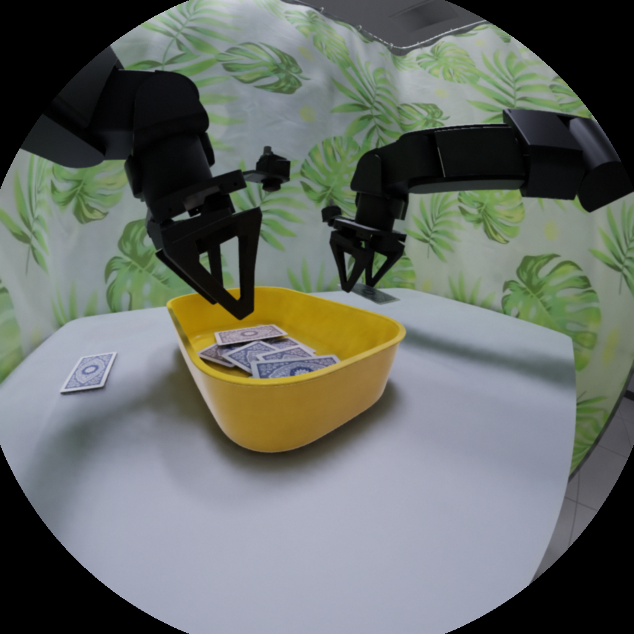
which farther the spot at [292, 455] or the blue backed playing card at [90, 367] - the blue backed playing card at [90, 367]
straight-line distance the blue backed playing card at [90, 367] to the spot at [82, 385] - 4 cm
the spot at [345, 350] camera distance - 24 cm
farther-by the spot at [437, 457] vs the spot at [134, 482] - 4 cm
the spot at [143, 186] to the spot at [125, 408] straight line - 17 cm
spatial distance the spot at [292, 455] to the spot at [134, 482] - 10 cm
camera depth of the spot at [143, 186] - 12 cm
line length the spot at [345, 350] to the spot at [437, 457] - 14 cm
